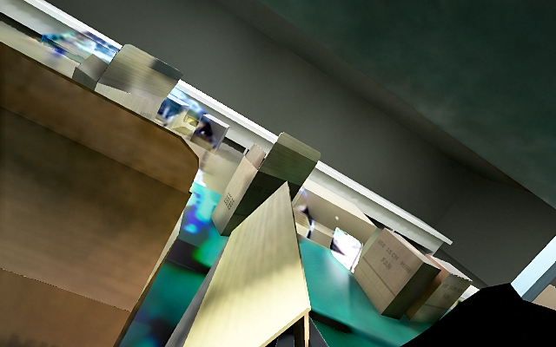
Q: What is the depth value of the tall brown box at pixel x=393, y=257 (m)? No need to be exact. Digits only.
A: 0.82
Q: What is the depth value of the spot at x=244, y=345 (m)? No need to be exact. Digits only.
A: 0.09
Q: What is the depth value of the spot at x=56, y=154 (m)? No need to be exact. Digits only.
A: 0.10
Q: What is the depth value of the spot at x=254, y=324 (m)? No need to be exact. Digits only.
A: 0.10
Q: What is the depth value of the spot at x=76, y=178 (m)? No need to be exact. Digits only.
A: 0.11
